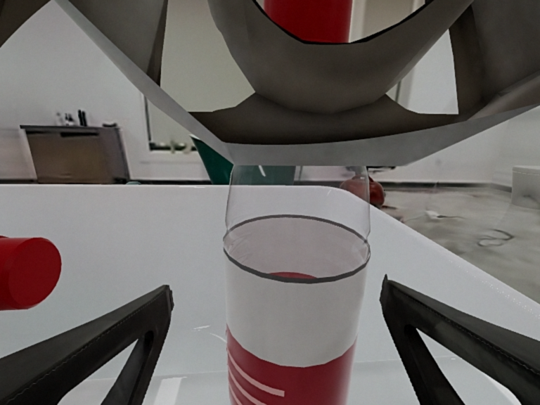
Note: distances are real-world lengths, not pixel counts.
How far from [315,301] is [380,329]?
1.517 ft

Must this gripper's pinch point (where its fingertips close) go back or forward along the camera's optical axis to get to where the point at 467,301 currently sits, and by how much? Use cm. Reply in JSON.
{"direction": "forward", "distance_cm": 21.4}

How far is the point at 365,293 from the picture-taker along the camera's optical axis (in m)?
0.523

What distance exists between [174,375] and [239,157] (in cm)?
22.1

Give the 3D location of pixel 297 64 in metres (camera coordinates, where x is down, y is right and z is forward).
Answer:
(-0.010, 0.002, 0.017)

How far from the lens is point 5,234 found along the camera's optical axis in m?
0.752

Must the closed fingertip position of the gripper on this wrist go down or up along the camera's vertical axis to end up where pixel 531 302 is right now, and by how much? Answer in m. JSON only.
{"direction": "down", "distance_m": 0.072}

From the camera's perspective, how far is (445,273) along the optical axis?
0.362 meters

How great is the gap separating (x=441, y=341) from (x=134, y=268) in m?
0.900

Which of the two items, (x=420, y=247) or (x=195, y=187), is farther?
(x=195, y=187)

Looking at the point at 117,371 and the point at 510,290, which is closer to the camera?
the point at 510,290

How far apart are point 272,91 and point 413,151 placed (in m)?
0.013

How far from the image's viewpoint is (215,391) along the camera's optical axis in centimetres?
17.1

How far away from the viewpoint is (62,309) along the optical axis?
0.787 meters

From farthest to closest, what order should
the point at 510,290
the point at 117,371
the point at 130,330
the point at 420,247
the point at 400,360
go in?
the point at 117,371
the point at 420,247
the point at 510,290
the point at 400,360
the point at 130,330

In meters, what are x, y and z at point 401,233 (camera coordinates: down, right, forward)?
(0.061, 0.255, 0.471)

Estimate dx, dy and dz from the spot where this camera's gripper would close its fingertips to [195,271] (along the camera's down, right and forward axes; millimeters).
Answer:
(194, -257, 712)

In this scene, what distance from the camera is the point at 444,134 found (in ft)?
0.051

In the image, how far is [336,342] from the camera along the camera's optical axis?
0.301ft

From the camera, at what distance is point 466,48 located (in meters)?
0.026

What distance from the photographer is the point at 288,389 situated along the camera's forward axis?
0.094 meters

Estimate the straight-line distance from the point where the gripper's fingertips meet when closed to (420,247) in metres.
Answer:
0.404

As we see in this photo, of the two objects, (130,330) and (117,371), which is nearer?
(130,330)

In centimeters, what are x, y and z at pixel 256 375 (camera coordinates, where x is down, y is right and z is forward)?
(6.9, -0.5, 9.7)

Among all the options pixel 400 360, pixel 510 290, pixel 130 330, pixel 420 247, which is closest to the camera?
pixel 130 330

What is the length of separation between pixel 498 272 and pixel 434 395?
186.5 centimetres

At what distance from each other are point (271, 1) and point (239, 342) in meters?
0.125
